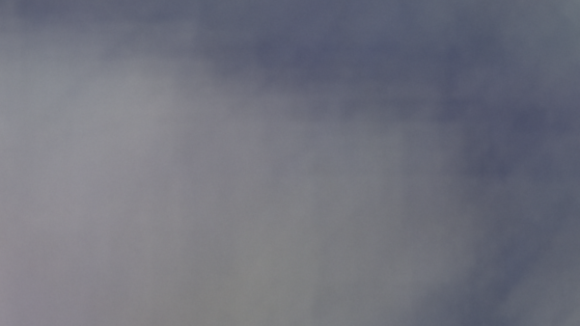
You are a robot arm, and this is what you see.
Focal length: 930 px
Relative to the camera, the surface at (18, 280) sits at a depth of 8 centimeters.
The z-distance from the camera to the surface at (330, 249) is 9 centimeters.
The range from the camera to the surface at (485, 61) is 8 centimeters.
